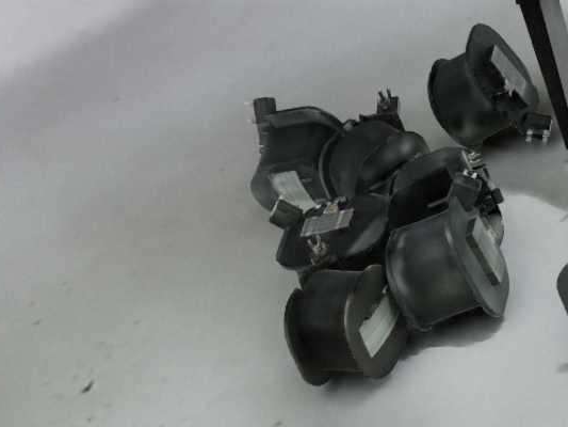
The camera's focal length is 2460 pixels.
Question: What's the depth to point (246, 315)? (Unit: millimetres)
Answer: 753 millimetres.

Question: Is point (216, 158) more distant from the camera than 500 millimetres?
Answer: Yep.

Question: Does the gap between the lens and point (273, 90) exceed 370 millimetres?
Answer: Yep.

